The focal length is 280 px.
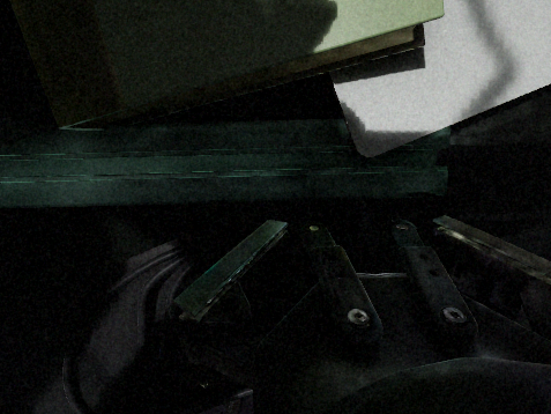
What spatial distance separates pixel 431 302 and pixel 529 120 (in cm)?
17.3

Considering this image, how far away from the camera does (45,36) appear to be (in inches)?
4.14

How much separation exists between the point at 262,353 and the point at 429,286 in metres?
0.053

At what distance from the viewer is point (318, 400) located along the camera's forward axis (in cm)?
6.2

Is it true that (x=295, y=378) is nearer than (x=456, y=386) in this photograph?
No

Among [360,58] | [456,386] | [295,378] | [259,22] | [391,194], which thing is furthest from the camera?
[391,194]

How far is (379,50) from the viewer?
109 mm

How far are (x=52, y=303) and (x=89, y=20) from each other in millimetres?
195

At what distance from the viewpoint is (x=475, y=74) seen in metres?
0.117

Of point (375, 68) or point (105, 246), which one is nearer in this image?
point (375, 68)

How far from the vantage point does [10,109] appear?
115mm

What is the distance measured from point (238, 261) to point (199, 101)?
0.244 feet

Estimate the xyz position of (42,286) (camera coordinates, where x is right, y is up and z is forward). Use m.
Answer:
(-0.152, -0.052, 0.196)

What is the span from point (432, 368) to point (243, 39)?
0.321ft

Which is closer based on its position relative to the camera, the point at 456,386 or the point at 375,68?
the point at 456,386

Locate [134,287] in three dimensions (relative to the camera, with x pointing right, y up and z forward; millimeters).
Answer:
(-97, -56, 205)

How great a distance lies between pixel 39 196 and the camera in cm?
14.3

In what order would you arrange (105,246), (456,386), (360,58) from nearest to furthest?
1. (456,386)
2. (360,58)
3. (105,246)

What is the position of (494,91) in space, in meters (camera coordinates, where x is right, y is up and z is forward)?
(0.096, 0.050, 0.118)

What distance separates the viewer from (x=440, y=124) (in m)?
0.120

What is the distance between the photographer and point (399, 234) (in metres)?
0.120

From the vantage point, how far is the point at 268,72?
10.7 cm
